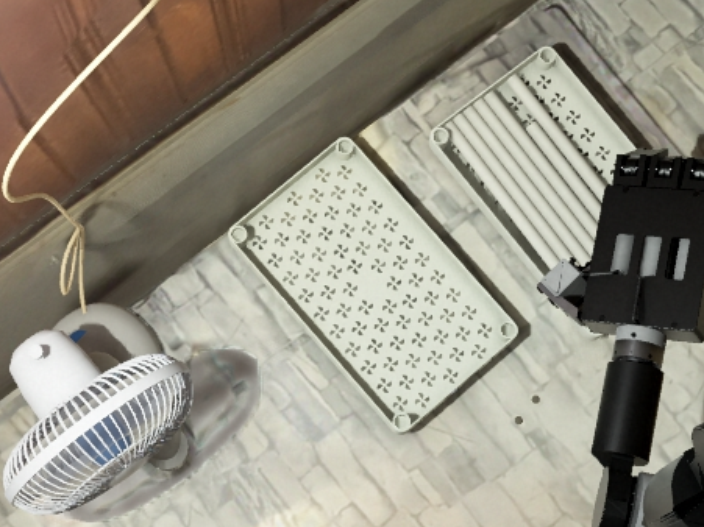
1. I'd like to know the distance between the white desk fan at [128, 404] and the white tube at [459, 139]. Roughly is fine.
0.5 m.
2. If I drew a straight line from the white perforated shelf tray at [425, 245] to the spot at pixel [667, 215], how long would it be? Roughly is fine.
0.3 m.
3. Camera-to-white perforated shelf tray at [425, 245] range? Roughly is fine.
1.8 m.
4. For this image, determine the depth of the white desk fan at [128, 404]. Roughly is fine.
1.6 m.
5. the spot at pixel [612, 385] further than 4 m from cam
Nope.
